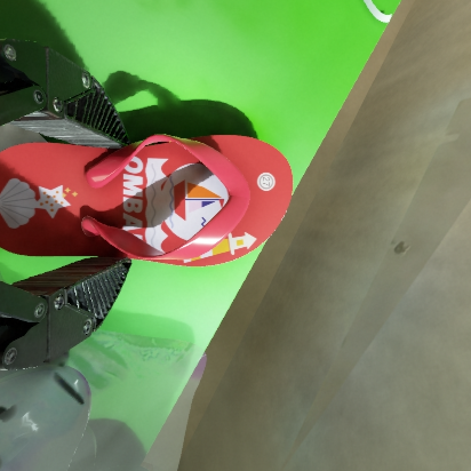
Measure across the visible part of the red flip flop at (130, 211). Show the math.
True span ≈ 6.0 cm
Endpoints: (130, 258), (132, 144)
Apparent span = √((132 − 130)² + (258 − 144)²) = 114 px
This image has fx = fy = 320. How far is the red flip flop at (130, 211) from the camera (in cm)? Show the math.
Distance = focal length × true span ÷ apparent span = 320 × 6.0 ÷ 114 = 16.8 cm
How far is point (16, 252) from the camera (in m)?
0.169
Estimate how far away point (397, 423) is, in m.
0.501
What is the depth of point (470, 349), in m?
0.465
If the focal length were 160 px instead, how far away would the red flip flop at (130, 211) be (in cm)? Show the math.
Distance = focal length × true span ÷ apparent span = 160 × 6.0 ÷ 114 = 8.4 cm
